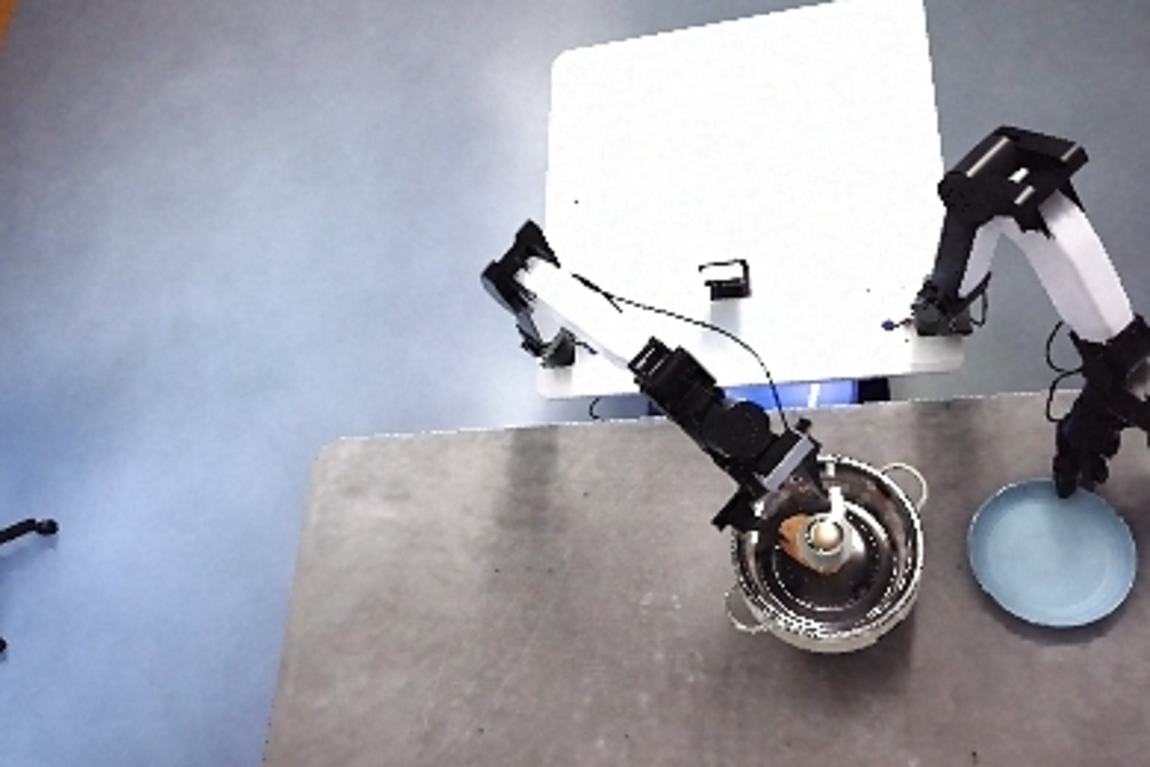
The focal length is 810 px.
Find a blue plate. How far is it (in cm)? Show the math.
Position in the image: (1006, 550)
Edge pixels: (1032, 622), (1068, 495)
Span in the image = sqrt((1068 - 1032)^2 + (622 - 495)^2) = 132 px
Physical span ≈ 18.0 cm
Depth = focal length * physical span / span in the image = 810 * 18.0 / 132 = 110.5 cm
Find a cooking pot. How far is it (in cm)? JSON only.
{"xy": [838, 641], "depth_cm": 100.6}
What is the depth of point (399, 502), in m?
1.373
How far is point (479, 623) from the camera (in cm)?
126.2
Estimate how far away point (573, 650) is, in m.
1.209
